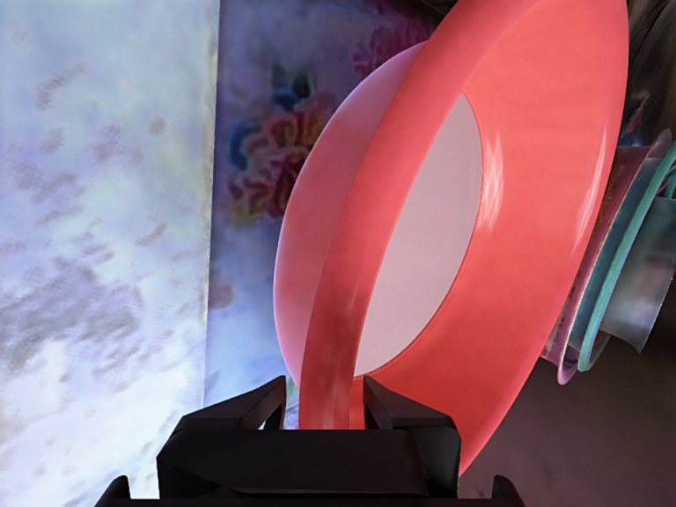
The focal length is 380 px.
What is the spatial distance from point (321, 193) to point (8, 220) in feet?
0.403

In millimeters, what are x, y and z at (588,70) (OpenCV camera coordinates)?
(182, -133, 277)

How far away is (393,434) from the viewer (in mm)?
106

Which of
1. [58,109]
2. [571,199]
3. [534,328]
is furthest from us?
[534,328]

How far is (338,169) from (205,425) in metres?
0.118

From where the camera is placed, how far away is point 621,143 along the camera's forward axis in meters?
0.762

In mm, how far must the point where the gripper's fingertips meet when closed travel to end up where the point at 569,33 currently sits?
263

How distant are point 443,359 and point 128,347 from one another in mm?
306

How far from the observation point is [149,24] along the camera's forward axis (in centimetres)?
15.3

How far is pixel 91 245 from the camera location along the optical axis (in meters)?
0.164

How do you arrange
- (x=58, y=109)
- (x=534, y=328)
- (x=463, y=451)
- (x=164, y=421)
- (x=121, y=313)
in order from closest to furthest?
(x=58, y=109), (x=121, y=313), (x=164, y=421), (x=463, y=451), (x=534, y=328)

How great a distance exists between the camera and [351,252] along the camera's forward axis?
0.124m

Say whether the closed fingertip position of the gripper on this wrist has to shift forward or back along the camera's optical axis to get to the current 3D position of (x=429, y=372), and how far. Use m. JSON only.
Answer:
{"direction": "forward", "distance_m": 0.201}

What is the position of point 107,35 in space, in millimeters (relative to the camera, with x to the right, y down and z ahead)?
(-88, -83, 145)

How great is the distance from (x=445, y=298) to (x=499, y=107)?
0.658ft

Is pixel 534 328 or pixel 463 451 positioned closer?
pixel 463 451

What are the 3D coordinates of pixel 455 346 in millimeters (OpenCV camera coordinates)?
(126, 99, 407)

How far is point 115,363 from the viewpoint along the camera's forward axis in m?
0.189

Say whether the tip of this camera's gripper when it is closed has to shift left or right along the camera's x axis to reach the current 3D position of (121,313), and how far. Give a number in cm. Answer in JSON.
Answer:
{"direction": "left", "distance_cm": 9.8}

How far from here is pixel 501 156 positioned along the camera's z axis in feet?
1.239

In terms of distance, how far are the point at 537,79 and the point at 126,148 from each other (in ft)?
0.968

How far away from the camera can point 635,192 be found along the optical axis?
0.422 metres

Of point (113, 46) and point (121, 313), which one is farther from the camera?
point (121, 313)

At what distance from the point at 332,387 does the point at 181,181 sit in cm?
11.9

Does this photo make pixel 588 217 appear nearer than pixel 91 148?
No

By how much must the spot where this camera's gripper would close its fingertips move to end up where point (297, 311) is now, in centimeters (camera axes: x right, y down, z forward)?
(-1.3, -3.7, 0.2)

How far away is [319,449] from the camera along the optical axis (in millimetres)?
103
